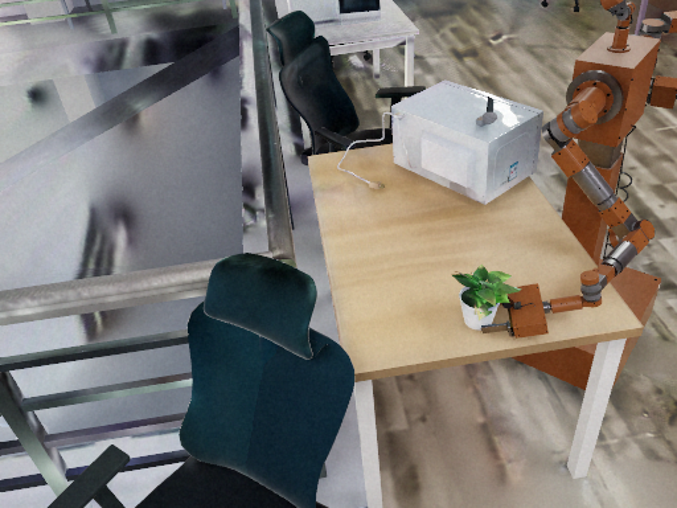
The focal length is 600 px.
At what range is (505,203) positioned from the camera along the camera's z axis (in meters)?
2.167

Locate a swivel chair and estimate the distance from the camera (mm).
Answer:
(254, 437), 1587 mm

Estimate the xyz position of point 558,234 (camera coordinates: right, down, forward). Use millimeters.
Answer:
(730, -64, 1995)

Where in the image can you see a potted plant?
[476,298]

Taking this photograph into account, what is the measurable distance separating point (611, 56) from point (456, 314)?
92.2cm

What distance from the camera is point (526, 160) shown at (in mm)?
2191

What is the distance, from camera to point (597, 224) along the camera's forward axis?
2172 mm

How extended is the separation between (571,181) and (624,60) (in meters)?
0.469

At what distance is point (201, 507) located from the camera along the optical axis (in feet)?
5.346

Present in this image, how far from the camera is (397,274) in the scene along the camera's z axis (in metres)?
1.911

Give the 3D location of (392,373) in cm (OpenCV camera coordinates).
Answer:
(14.5, 32.3, 162.6)

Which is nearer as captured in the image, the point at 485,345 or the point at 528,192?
the point at 485,345

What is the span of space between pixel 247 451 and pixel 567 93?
56.17 inches

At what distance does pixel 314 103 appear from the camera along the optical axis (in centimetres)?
314.4

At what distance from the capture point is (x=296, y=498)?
1.550 m

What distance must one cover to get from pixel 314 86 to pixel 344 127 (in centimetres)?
28.0

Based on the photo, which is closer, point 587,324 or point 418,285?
point 587,324

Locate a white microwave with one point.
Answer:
[447,144]

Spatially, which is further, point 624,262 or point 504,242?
point 504,242

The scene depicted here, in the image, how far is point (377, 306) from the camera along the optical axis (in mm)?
1805
